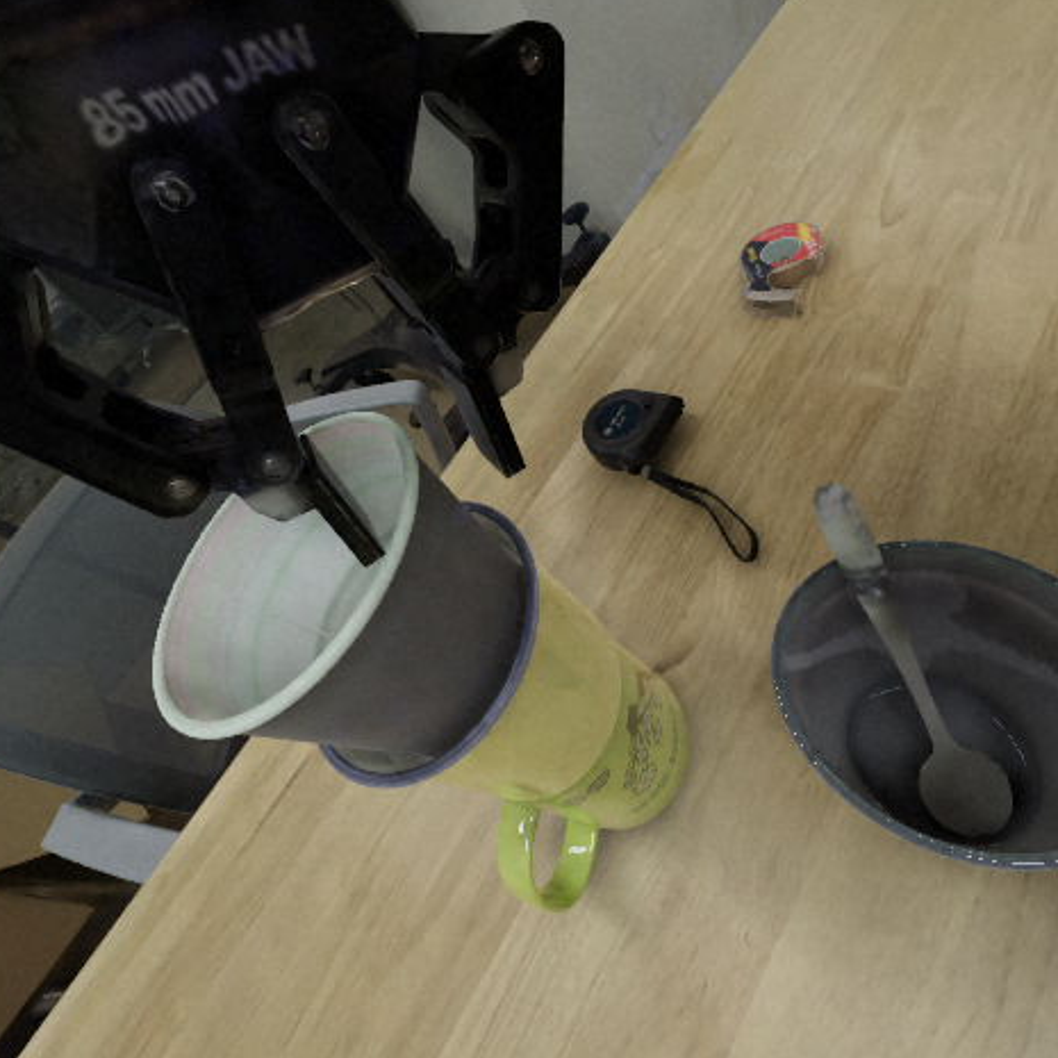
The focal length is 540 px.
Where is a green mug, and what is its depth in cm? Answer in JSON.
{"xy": [615, 799], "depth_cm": 23.7}
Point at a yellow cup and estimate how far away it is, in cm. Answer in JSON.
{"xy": [581, 672], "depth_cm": 19.0}
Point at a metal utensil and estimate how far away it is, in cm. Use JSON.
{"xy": [965, 802], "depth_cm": 20.4}
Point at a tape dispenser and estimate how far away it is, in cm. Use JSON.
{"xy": [811, 253], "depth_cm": 40.7}
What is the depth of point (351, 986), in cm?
30.3
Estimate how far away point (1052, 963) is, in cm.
18.8
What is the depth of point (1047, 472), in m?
0.269
